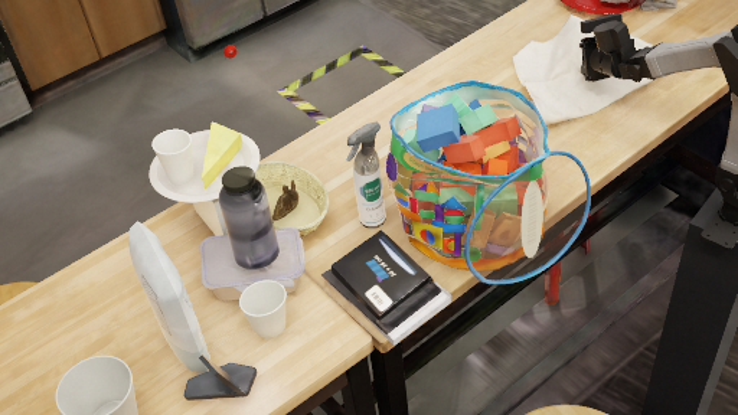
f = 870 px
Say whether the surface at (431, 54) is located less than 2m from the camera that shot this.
No

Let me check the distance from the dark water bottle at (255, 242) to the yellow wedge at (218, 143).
0.26m

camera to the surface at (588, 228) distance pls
2.70m

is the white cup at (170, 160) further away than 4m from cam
No

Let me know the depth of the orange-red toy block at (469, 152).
1.63m

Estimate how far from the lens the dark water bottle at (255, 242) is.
1.67m

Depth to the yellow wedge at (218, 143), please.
1.80m

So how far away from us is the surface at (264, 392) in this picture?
1.61m

